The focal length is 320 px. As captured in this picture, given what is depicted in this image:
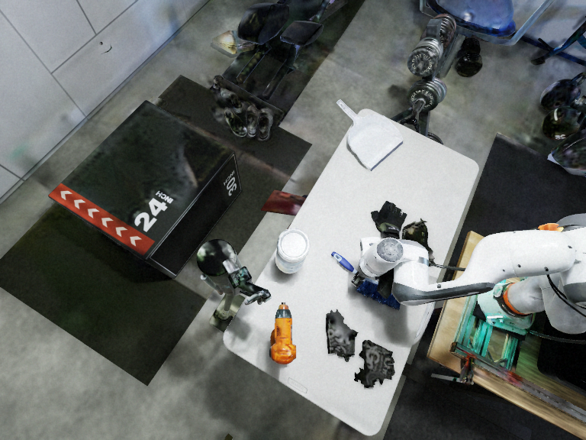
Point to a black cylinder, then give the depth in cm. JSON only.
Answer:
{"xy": [219, 276], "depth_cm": 89.3}

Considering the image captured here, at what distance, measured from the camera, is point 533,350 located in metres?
1.30

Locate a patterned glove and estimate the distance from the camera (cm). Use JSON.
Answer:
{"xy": [338, 338], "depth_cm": 111.6}

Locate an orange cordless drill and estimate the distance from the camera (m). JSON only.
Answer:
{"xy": [282, 319], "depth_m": 0.902}

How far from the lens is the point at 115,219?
1.61 metres

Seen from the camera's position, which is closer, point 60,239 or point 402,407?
point 402,407

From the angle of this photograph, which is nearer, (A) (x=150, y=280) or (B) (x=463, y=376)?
(B) (x=463, y=376)

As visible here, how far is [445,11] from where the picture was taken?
209.3cm

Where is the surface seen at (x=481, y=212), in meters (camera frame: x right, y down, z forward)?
(1.376, -0.053, 2.332)

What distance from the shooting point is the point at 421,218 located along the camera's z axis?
1.33 m

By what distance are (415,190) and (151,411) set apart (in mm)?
1791

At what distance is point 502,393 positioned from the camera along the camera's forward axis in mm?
1234

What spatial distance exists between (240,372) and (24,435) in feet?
3.74

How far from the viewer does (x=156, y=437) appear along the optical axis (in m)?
1.70

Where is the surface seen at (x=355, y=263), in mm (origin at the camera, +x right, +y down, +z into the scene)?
(241, 170, 1237)

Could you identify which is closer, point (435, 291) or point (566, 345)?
point (435, 291)

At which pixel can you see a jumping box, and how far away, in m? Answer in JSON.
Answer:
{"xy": [154, 190], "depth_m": 1.679}

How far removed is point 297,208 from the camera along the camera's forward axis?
223.5cm

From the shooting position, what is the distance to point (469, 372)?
3.931 feet

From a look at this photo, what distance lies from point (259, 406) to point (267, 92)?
2145mm

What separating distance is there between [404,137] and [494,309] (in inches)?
31.89

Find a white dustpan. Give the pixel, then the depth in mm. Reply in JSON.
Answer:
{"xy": [369, 133], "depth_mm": 1463}
